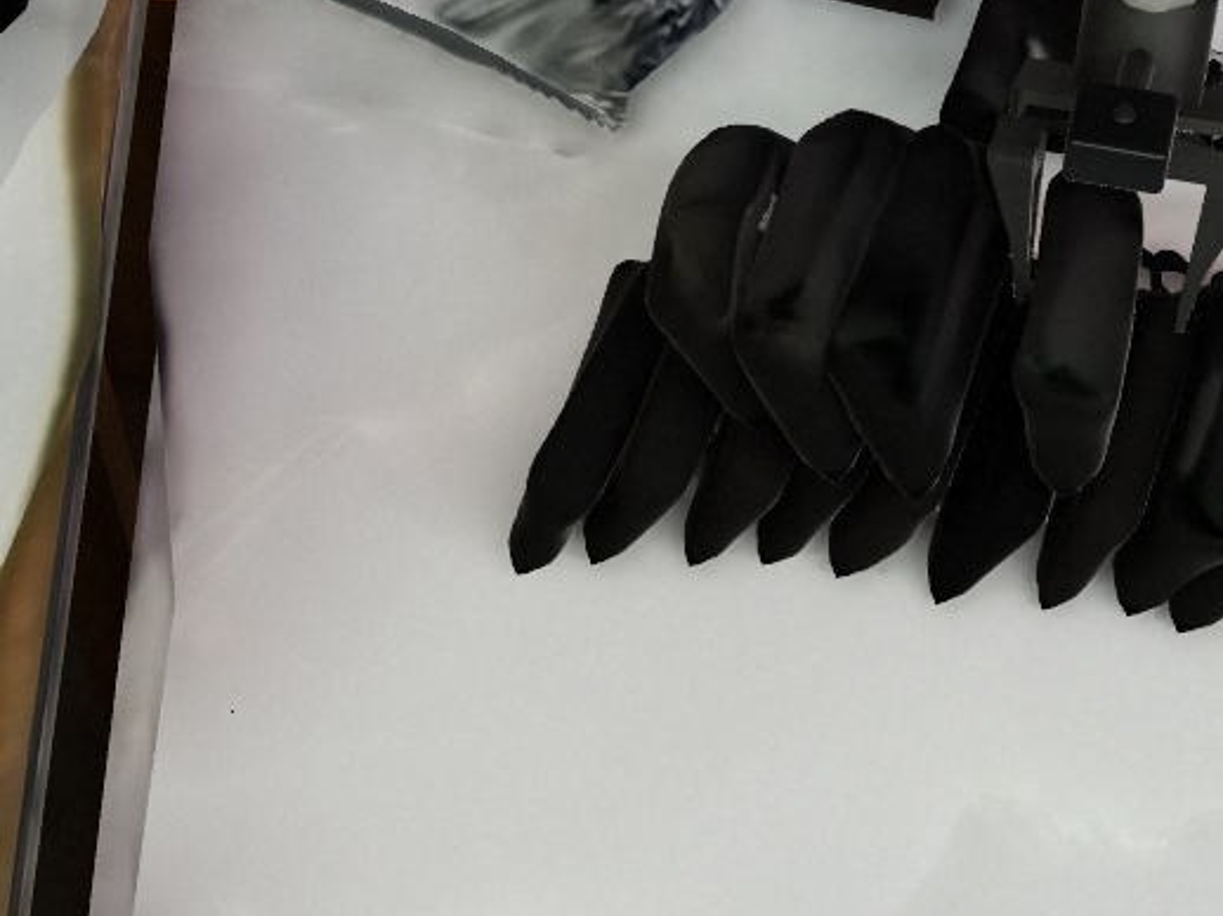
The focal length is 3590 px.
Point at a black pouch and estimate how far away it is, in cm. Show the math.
Location: (1087, 322)
Endpoints: (1024, 327), (1130, 346)
Size in pixels = sqrt((1130 - 1024)**2 + (346 - 327)**2) = 108 px
Actual size ~ 4.6 cm
Depth = focal length * actual size / size in pixels = 3590 * 4.6 / 108 = 152.9 cm
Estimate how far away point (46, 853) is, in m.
2.35
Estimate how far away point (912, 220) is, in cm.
156.1
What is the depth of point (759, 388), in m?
1.54
